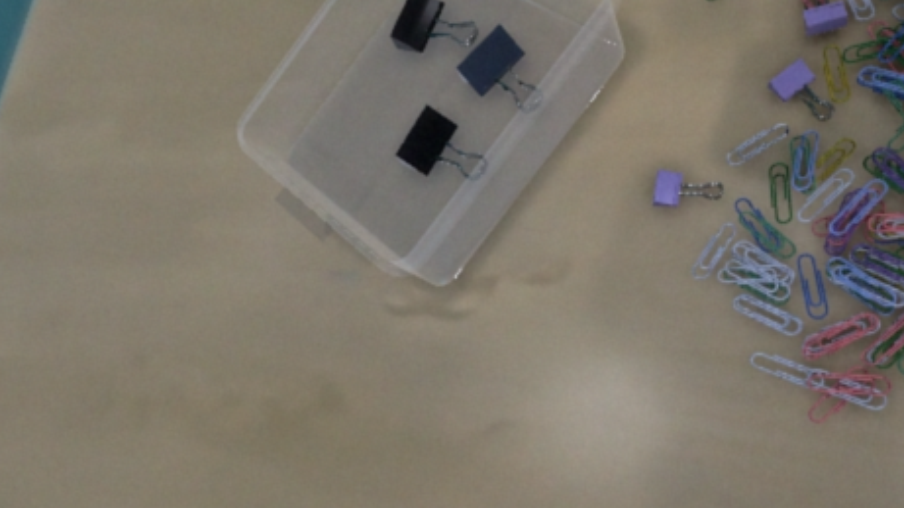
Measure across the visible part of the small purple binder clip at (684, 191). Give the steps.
Real size ≈ 3.0 cm
Endpoints: (655, 187), (721, 198)
Apparent size = sqrt((721 - 655)^2 + (198 - 187)^2) = 67 px
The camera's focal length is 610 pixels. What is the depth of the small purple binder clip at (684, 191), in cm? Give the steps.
Depth = focal length * real size / apparent size = 610 * 3.0 / 67 = 27.3 cm
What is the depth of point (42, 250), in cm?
44.3
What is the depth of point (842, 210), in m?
0.25
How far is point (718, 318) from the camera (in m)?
0.27
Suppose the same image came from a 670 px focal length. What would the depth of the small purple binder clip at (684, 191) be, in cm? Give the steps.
Depth = focal length * real size / apparent size = 670 * 3.0 / 67 = 30.0 cm
